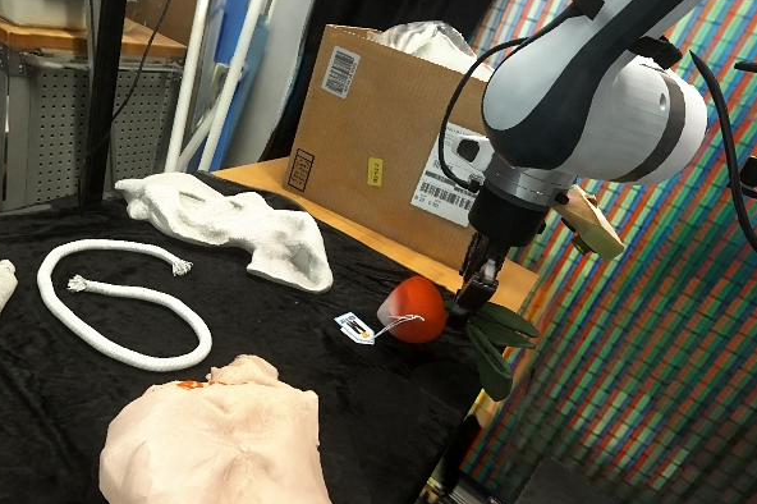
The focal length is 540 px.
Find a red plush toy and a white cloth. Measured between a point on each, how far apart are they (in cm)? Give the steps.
Red plush toy: at (402, 316), depth ≈ 60.7 cm
White cloth: at (278, 257), depth ≈ 76.1 cm
Difference in the image plane ≈ 16.3 cm
Depth difference = 76.1 − 60.7 = 15.4 cm
Total distance = √(difference in the image plane² + depth difference²) = √(16.3² + 15.4²) = 22.4 cm
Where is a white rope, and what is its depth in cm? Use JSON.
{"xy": [178, 308], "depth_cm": 60.7}
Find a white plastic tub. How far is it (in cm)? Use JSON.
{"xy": [69, 8], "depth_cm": 128.0}
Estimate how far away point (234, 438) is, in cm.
39.9
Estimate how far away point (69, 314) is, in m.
0.54
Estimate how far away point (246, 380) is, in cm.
49.2
